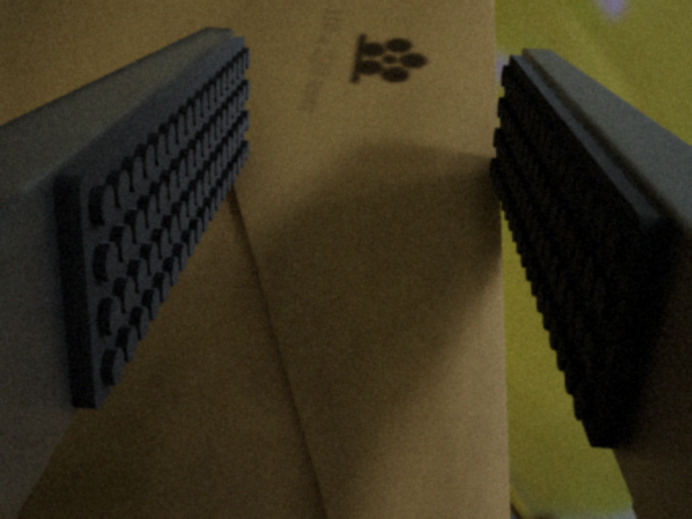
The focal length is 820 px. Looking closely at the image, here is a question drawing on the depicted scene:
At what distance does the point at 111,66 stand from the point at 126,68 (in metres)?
0.07

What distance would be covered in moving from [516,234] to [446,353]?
0.02m

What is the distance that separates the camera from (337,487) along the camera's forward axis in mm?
92

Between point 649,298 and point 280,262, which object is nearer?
point 649,298

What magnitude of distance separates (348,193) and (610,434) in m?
0.07

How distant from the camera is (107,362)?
0.221 ft

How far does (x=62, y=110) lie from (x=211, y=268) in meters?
0.05

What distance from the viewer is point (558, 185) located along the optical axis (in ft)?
0.28

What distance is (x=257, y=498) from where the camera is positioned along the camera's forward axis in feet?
0.31

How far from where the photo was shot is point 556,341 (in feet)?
0.25

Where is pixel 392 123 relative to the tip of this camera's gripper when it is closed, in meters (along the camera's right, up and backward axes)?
(0.004, 0.000, -0.012)

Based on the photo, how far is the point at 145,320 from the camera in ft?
0.25

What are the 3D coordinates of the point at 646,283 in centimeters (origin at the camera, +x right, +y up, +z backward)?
(2.2, -0.2, -6.0)

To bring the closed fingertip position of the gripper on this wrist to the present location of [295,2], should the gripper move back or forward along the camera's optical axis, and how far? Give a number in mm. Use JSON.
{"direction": "forward", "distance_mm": 41}

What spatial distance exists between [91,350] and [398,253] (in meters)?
0.06

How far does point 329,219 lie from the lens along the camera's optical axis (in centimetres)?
12.4

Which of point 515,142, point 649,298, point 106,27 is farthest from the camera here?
point 106,27

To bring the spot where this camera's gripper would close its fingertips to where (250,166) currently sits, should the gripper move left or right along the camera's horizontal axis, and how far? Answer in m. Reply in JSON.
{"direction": "left", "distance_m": 0.020}

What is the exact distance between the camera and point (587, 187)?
0.234 feet

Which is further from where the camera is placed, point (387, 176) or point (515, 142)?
point (387, 176)

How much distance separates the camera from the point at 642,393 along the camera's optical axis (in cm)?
6.1

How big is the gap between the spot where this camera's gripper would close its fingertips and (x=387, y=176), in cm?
1.1

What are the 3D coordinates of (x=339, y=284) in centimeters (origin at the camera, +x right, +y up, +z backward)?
(-0.1, -0.3, -11.4)

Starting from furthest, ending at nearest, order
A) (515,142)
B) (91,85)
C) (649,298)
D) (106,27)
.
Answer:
1. (106,27)
2. (515,142)
3. (91,85)
4. (649,298)

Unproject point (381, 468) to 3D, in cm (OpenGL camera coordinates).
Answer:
(0.4, -2.4, -9.4)

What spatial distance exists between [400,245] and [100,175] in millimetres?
62

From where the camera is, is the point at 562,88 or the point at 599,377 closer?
the point at 599,377
